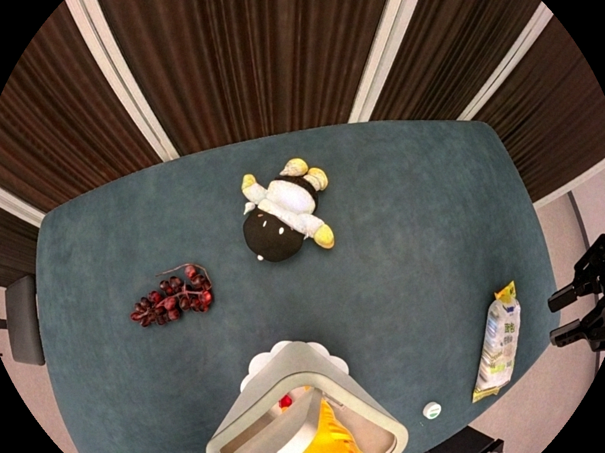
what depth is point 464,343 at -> 12.1 inches
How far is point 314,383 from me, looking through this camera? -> 5.4 inches
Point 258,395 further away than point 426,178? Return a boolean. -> false
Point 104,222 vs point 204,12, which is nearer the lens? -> point 204,12
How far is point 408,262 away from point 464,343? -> 8.0 inches
